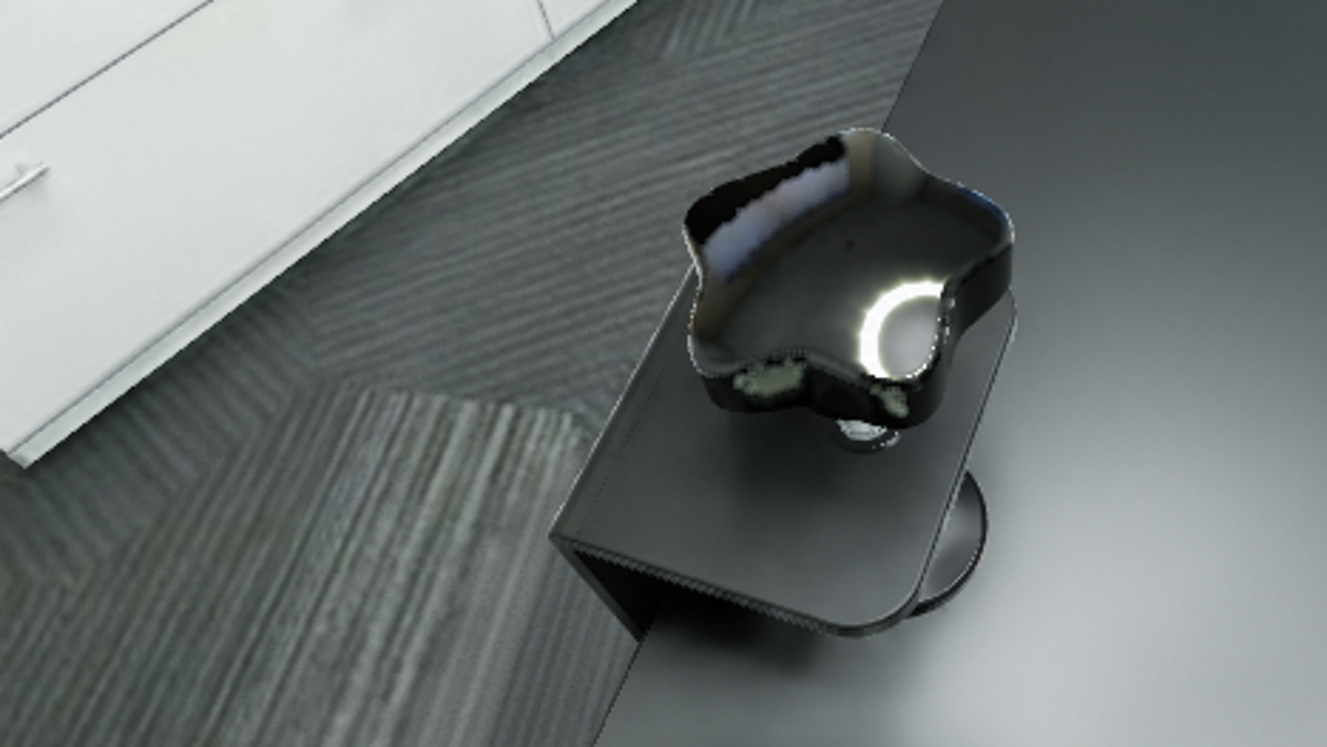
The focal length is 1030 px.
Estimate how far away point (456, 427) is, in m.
1.265
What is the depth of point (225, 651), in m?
1.148
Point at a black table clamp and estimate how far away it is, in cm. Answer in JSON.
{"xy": [865, 410], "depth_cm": 13.8}
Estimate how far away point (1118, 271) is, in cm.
24.5
